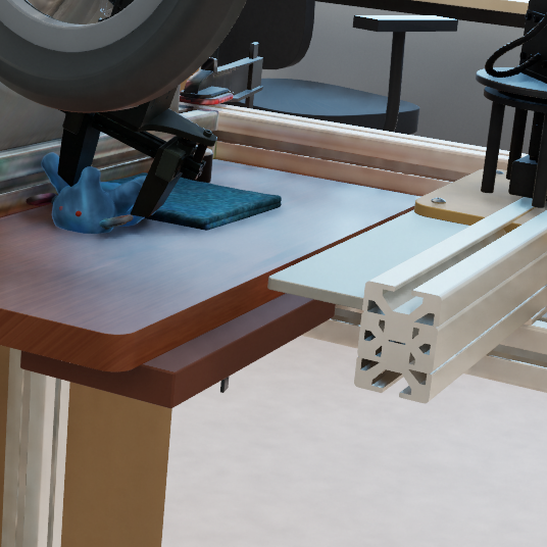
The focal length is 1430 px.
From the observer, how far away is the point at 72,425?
4.489 feet

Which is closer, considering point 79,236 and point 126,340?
point 126,340

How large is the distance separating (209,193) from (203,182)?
5.5cm

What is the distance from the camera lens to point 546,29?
33.83 inches

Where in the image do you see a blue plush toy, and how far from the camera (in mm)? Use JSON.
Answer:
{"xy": [83, 215], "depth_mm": 857}

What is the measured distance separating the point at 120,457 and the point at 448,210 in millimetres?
709

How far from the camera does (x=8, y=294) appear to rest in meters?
0.728

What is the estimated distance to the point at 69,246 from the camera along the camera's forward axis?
0.830m

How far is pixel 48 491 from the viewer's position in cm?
121.4

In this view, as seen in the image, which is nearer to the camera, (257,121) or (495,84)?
(495,84)

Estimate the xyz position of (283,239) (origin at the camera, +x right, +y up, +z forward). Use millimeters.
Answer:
(6, 21, 894)

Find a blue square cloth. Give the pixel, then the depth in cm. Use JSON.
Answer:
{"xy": [238, 203], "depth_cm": 94.4}

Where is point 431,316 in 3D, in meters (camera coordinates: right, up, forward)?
(0.074, -0.020, 0.676)

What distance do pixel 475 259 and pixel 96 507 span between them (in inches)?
31.66

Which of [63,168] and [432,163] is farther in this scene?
[432,163]

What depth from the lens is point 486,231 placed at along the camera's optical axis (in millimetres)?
795

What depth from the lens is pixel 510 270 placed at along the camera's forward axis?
2.491 ft

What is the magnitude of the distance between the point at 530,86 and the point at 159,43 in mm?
277

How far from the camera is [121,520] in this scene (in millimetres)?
1499
